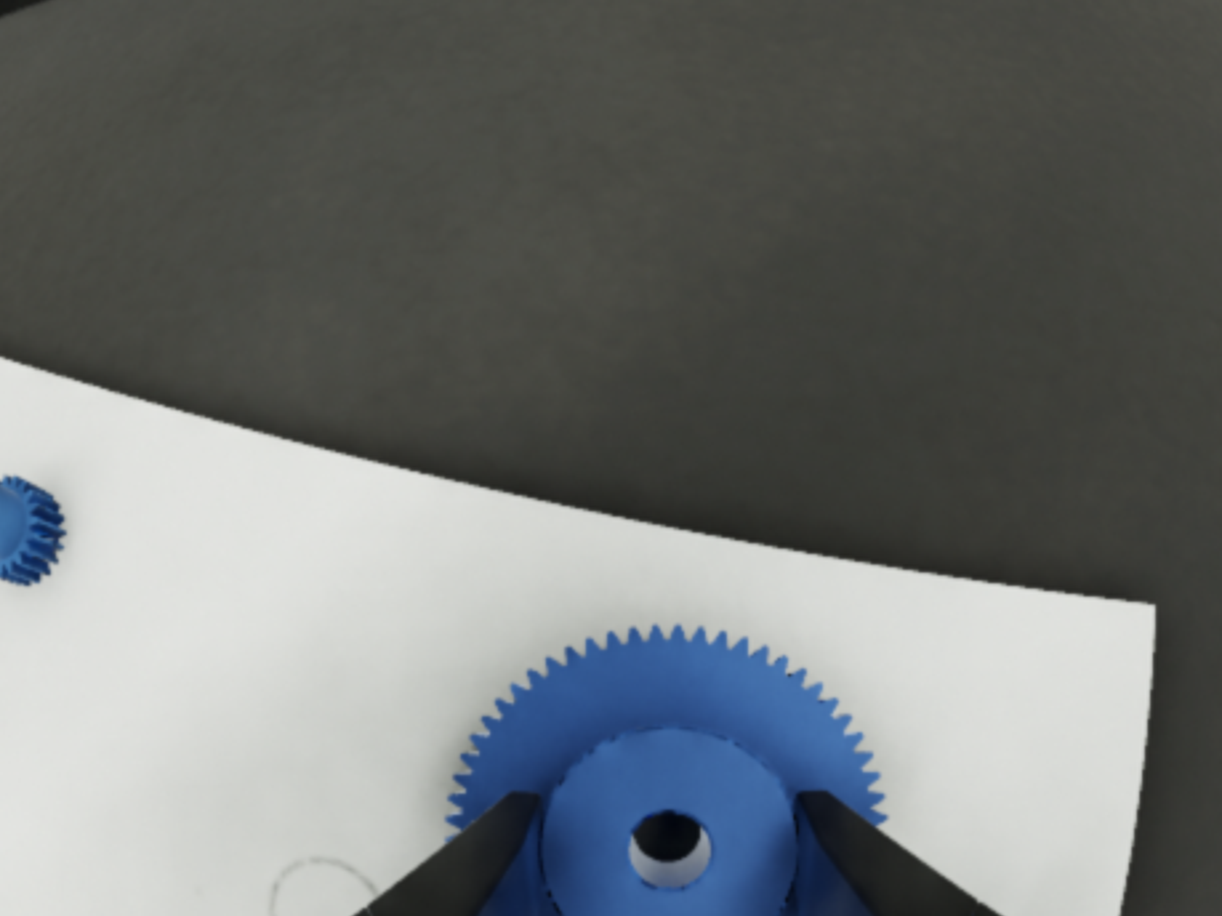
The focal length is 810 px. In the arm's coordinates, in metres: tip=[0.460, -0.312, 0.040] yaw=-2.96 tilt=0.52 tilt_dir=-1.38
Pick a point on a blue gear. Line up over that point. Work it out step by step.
Blue gear: at (19, 525)
Going straight down, the gripper lands at: (657, 806)
Gap right in the image ≈ -0.128 m
Gap up in the image ≈ 0.039 m
Image right, in the arm's axes = (cos(yaw), sin(yaw)) = (cos(-2.96), sin(-2.96)) = (-0.984, -0.181)
Image up, in the arm's axes = (-sin(yaw), cos(yaw)) = (0.181, -0.984)
Move = gap right · image right + gap up · image up = -0.128 · (-0.984, -0.181) + 0.039 · (0.181, -0.984) = (0.133, -0.015) m
Target = tip + move = (0.460, -0.312) + (0.133, -0.015) = (0.593, -0.327) m
Distance to move = √(0.133² + (-0.015)²) = 0.134 m
Lined up to begin with (within 0.02 m)? 0.134 ≥ 0.02, so no
